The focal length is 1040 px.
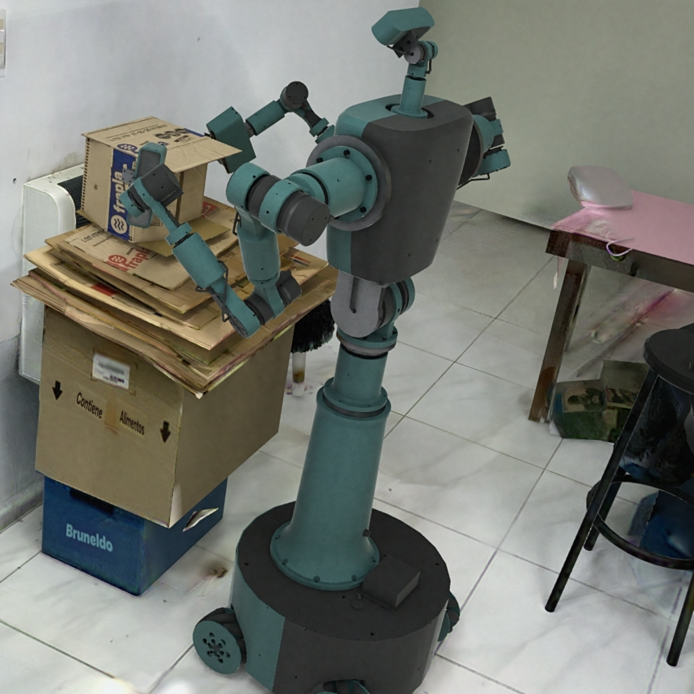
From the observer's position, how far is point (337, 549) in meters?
2.262

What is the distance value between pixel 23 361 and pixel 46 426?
21.6 centimetres

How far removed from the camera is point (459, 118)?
1919mm

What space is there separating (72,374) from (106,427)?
0.458ft

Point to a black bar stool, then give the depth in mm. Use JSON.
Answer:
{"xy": [670, 361], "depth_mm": 2421}

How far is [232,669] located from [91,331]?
0.809 m

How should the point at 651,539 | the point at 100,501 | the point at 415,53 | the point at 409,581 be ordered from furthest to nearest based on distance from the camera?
1. the point at 651,539
2. the point at 100,501
3. the point at 409,581
4. the point at 415,53

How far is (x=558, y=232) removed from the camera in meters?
3.132

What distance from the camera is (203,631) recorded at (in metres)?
2.317

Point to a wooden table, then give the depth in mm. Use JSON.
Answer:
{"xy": [660, 245], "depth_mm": 3140}

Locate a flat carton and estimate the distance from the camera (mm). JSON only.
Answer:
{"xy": [171, 366], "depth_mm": 2099}

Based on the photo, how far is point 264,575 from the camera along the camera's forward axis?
227.2cm

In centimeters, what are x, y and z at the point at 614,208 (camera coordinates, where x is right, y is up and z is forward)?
(87.0, 45.1, 338.5)

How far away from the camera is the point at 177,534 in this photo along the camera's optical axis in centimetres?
261.2

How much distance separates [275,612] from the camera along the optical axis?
2176mm

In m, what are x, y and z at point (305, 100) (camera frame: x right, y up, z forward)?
(-0.096, 0.576, 2.432)

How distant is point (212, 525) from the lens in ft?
9.187

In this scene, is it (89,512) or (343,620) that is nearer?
(343,620)

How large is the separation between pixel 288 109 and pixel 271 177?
33.37 inches
